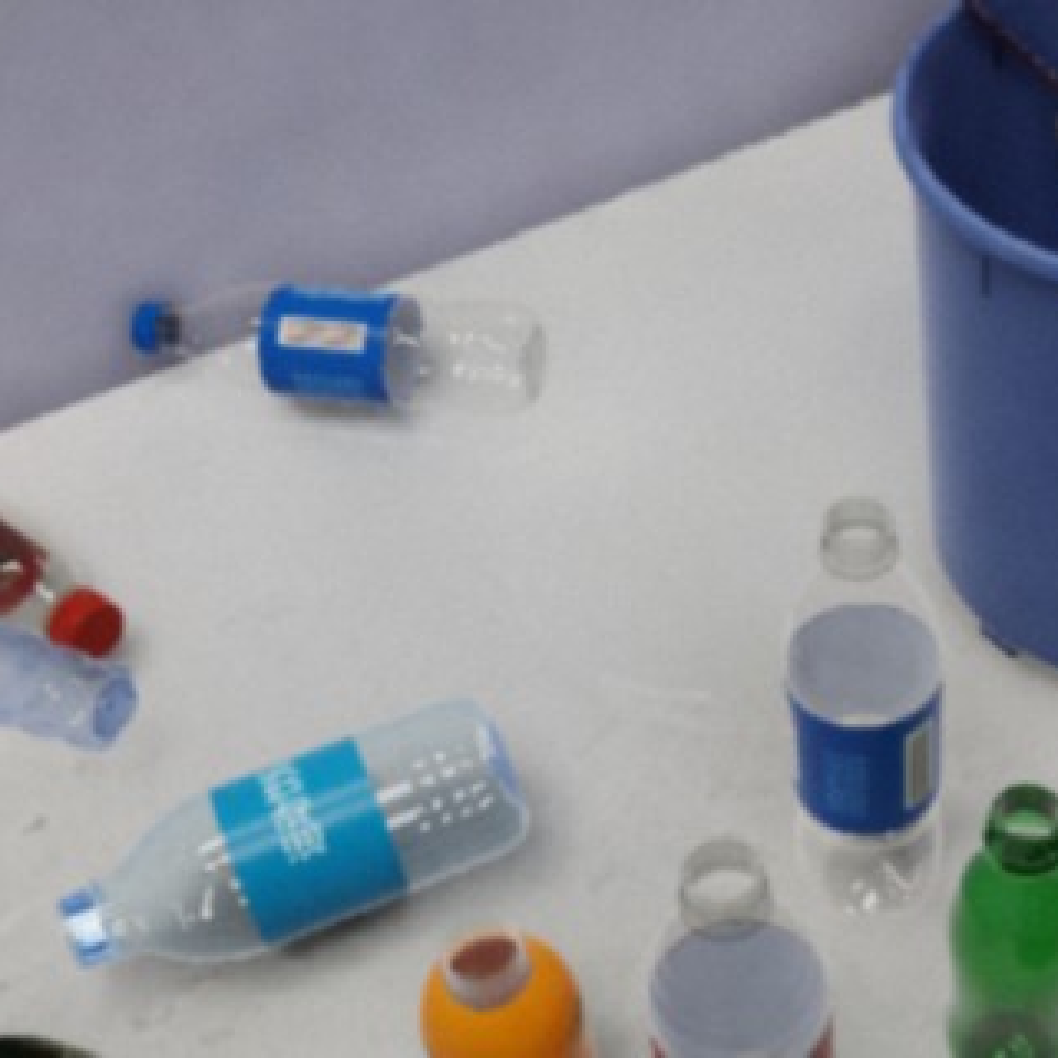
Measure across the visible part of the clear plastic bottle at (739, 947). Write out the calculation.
Physical size ≈ 5.6 cm
Edges: (651, 947), (819, 947)
Size in the image = 819 - 651 = 168 px
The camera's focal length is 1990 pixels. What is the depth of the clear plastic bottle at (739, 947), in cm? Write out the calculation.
Distance = focal length · physical size / size in the image = 1990 · 5.6 / 168 = 66.3 cm
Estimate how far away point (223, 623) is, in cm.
102.0
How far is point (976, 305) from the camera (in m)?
0.809
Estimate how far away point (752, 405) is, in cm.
110.4
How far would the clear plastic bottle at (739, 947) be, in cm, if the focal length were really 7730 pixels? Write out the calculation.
Distance = focal length · physical size / size in the image = 7730 · 5.6 / 168 = 257.7 cm
